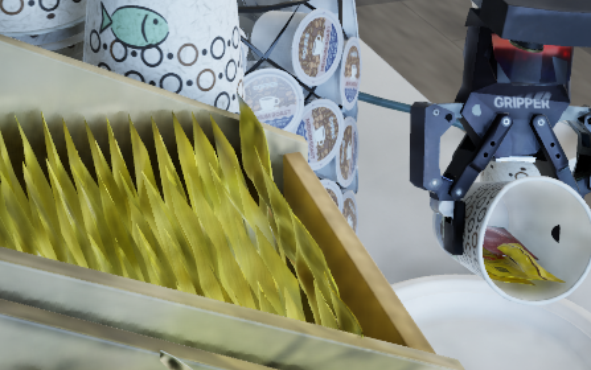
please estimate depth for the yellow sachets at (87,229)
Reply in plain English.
Around 41.0 cm.
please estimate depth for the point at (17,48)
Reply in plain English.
Around 43.0 cm.
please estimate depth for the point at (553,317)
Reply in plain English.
Around 88.2 cm.
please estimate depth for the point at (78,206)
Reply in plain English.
Around 44.2 cm.
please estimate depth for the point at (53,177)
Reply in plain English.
Around 40.3 cm.
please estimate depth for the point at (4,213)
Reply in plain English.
Around 43.2 cm.
